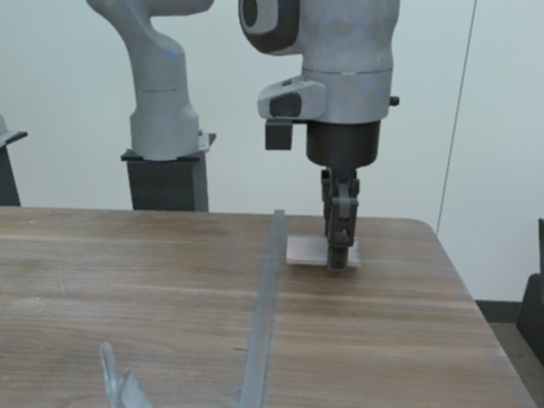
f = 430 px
[request] I want the one farther from the camera, the point at (229, 385) or the point at (352, 141). Use a full sentence.
[reply] Seen from the camera, of the point at (229, 385) and the point at (352, 141) the further one is the point at (352, 141).
[request] For this image, determine the depth of the point at (376, 379). [mm] Use a full sentence.
[reply] The point at (376, 379) is at a depth of 362 mm.
[request] Need to know the nearer one: the point at (51, 303) or the point at (16, 396). Use a full sentence.
[reply] Out of the point at (51, 303) and the point at (16, 396), closest to the camera is the point at (16, 396).
[request] What's nearer the camera in this picture, the point at (164, 257) or the point at (176, 353)? Use a full sentence.
[reply] Between the point at (164, 257) and the point at (176, 353), the one more in the foreground is the point at (176, 353).
